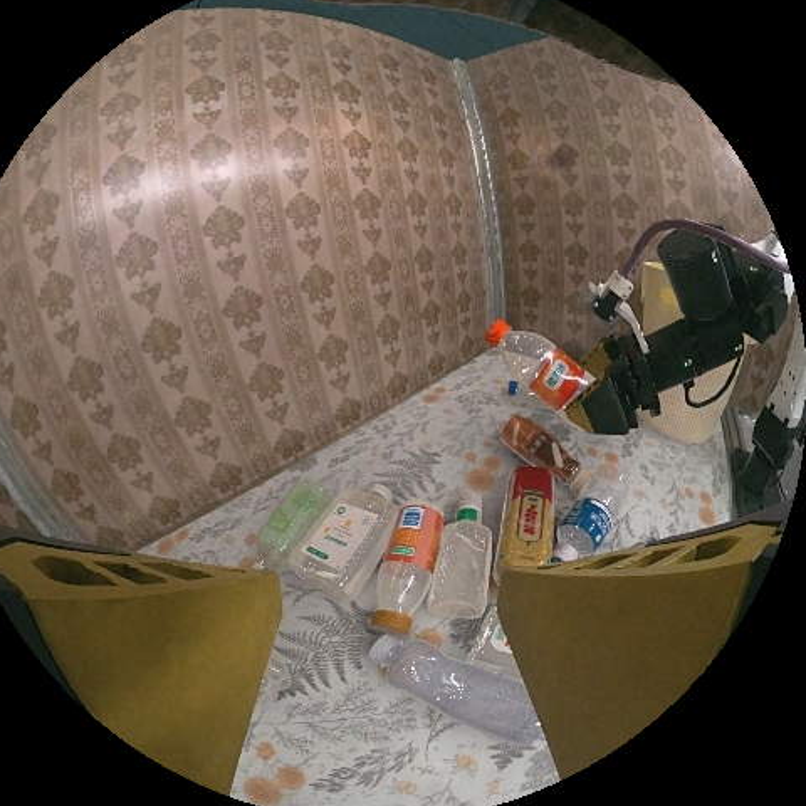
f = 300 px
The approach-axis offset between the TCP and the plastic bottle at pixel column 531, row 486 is 25.5 cm.
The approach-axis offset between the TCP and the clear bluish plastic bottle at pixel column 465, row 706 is 9.1 cm.
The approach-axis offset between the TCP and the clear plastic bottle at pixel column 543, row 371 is 19.3 cm.
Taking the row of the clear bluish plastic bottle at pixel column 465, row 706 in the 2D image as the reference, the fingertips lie above it.
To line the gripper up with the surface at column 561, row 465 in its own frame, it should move 26.3 cm right and 2.3 cm down.
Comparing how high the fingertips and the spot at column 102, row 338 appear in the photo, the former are lower.
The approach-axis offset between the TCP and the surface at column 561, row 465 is 30.6 cm.
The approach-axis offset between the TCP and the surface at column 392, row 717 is 12.5 cm.
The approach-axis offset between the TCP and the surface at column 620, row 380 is 12.9 cm.
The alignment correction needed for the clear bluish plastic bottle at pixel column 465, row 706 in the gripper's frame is 6.6 cm right and 18.5 cm down.
